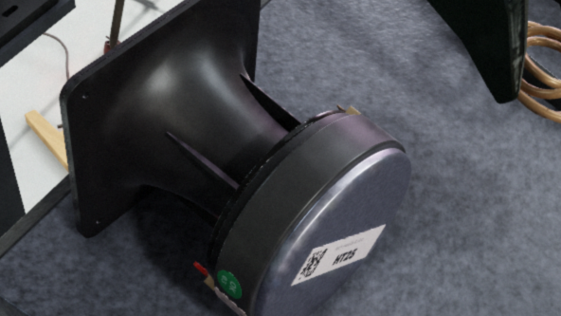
Looking at this photo, would you say the spot at pixel (x=387, y=83) is nearer to the camera than the horn tweeter at (x=299, y=243)? Write 1 for yes and 0 for no.
Answer:
0
Is the camera more than 20 centimetres away from the spot at pixel (x=257, y=23)? Write 1 for yes and 0 for no.
Answer:
1
Which one's further back, the spot at pixel (x=33, y=102) or the spot at pixel (x=101, y=139)?
Answer:
the spot at pixel (x=33, y=102)
